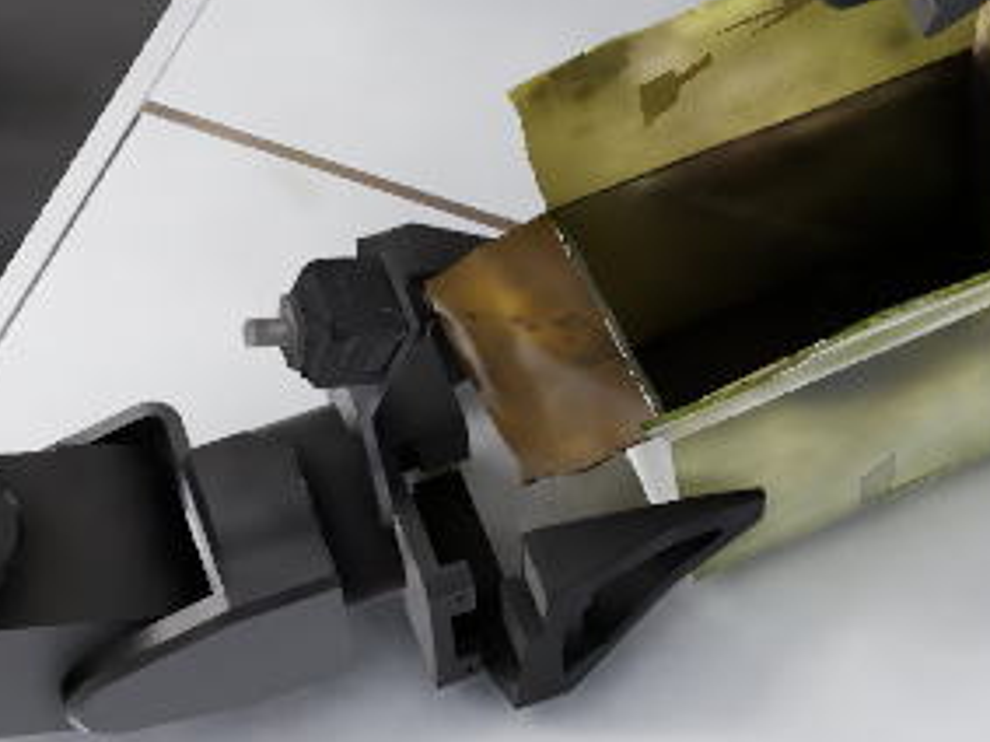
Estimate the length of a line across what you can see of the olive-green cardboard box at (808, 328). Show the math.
Real span ~ 15.6 cm
Edge pixels: (671, 18), (884, 499)
Span in pixels = sqrt((884 - 671)**2 + (499 - 18)**2) = 526 px
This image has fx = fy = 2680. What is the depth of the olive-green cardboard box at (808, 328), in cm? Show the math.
Depth = focal length * real span / span in pixels = 2680 * 15.6 / 526 = 79.5 cm
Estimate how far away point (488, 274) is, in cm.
74.1
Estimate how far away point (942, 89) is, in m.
0.77
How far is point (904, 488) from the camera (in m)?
0.79
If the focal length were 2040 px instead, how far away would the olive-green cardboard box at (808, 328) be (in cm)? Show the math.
Depth = focal length * real span / span in pixels = 2040 * 15.6 / 526 = 60.5 cm
